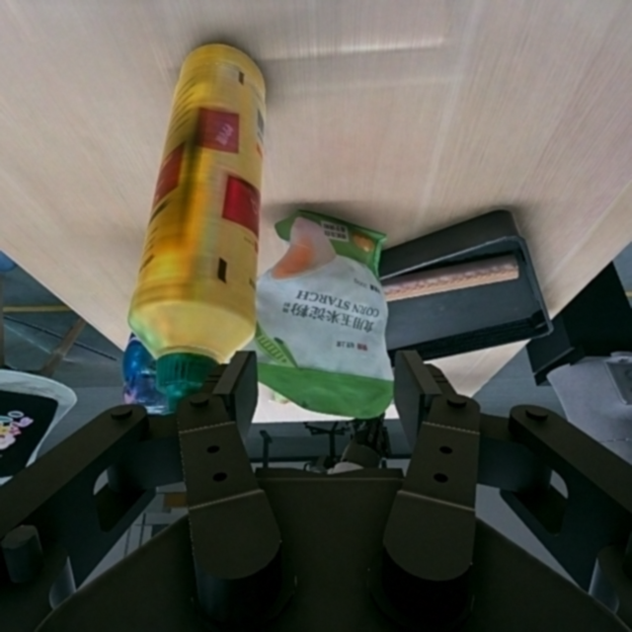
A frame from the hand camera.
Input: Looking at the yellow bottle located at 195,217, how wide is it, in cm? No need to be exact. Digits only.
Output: 6
